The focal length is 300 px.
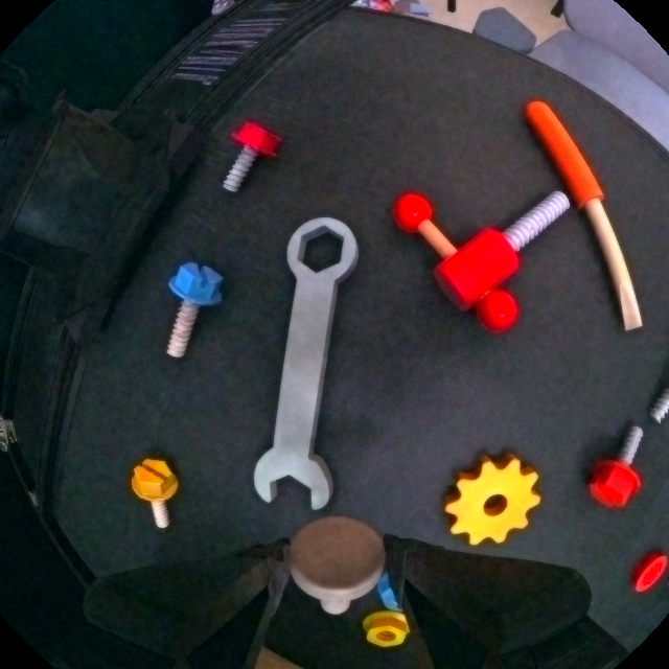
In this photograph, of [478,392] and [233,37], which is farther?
[233,37]

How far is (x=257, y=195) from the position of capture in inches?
7.02

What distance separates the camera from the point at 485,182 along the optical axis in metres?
0.145

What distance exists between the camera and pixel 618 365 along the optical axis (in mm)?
119

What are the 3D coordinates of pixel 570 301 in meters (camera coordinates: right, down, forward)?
(0.131, -0.018, 0.130)

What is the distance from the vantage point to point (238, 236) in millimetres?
179

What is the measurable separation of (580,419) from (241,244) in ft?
0.751

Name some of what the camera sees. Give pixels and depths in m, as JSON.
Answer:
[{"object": "orange screwdriver", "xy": [580, 174], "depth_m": 0.113}, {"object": "blue-headed bolt", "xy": [189, 284], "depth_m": 0.148}, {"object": "toy gear", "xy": [468, 499], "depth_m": 0.127}, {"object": "toy peg", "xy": [330, 569], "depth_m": 0.077}, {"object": "red toy vice screw", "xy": [465, 280], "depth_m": 0.121}, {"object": "grey wrench", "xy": [299, 364], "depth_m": 0.152}]

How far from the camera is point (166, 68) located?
0.746 ft

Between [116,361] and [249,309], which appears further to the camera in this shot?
[116,361]

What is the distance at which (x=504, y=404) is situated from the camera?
5.36 inches

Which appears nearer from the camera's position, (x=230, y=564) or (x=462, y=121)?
(x=230, y=564)

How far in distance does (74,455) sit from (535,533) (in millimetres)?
405

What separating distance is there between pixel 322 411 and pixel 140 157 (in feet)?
0.733

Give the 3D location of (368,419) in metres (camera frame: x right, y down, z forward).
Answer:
(0.018, 0.045, 0.152)

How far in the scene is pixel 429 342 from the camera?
14.8cm

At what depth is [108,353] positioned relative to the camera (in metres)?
0.204

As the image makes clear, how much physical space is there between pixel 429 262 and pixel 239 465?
16.2 cm
